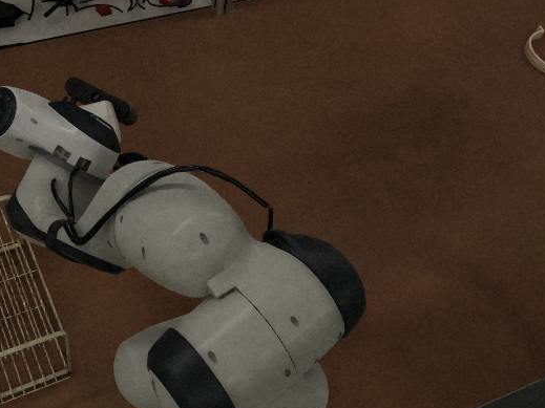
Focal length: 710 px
Depth reading at point (371, 282)?
1: 3.10 m
2: 1.49 m
=> 2
What distance separates point (268, 363) from the camera?
1: 0.96 m
2: 0.61 m
=> 2
Checking: how far is point (311, 137) from my camera right now?
1: 1.69 m
2: 2.66 m
=> 1
Please compute the straight-line distance between point (268, 363) and point (49, 59).
1: 4.39 m
2: 0.69 m
3: 1.28 m
4: 2.37 m
=> 3
Camera distance of point (279, 146)?
1: 1.08 m
2: 0.71 m
3: 1.65 m
4: 2.52 m
=> 3
How far does point (360, 251) lie from the point of view of this shot?
1: 4.05 m
2: 2.49 m
3: 1.53 m
=> 3
Give the depth of point (378, 35) relative to the camera.
1: 1.94 m
2: 15.13 m
3: 7.63 m
4: 3.85 m
=> 1
Point (49, 59) — depth?
1: 1.06 m
2: 0.68 m
3: 1.67 m
=> 3
